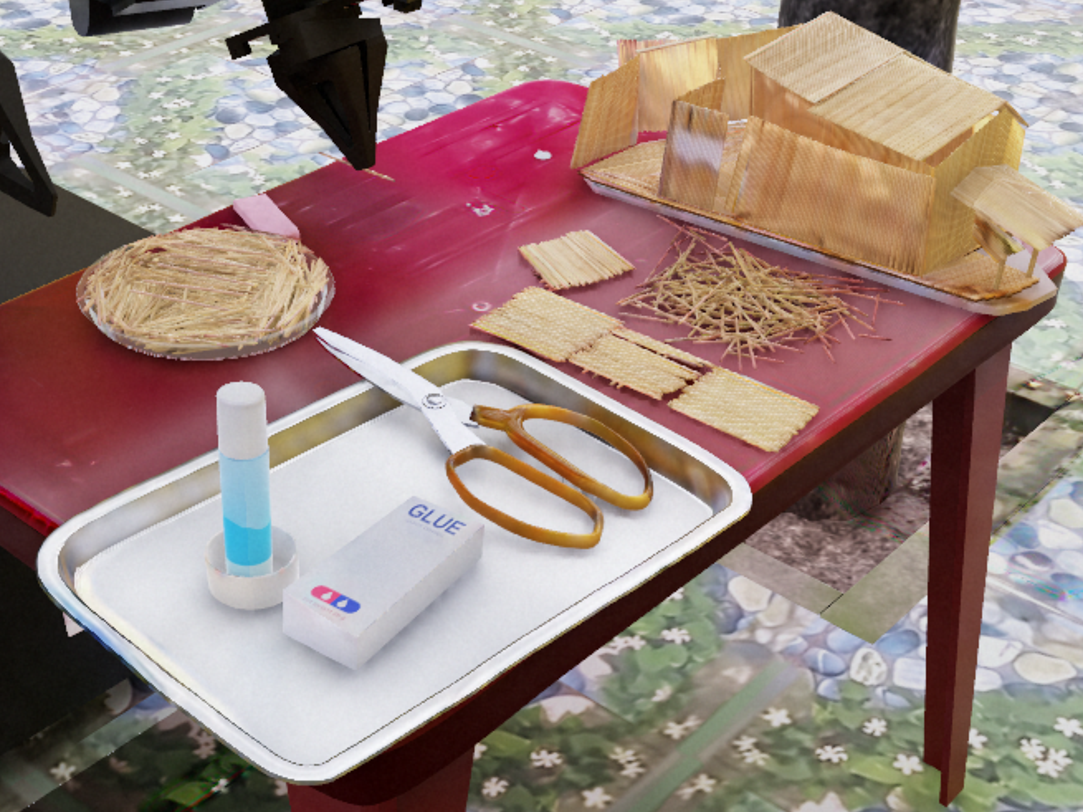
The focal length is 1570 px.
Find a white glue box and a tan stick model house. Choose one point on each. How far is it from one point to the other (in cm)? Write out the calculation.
White glue box: pixel (359, 604), depth: about 70.3 cm
Tan stick model house: pixel (840, 161), depth: about 97.3 cm
Gap in the image plane: about 39.7 cm
Depth gap = 97.3 - 70.3 = 27.0 cm
Total distance = sqrt(gap in the image plane^2 + depth gap^2) = sqrt(39.7^2 + 27.0^2) = 48.0 cm
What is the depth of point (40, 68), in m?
2.572
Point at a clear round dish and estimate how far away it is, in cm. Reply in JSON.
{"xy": [247, 349], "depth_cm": 90.5}
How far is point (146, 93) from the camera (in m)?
2.499
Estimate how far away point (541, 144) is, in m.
1.148
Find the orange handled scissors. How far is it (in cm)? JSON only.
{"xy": [458, 412], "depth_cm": 84.0}
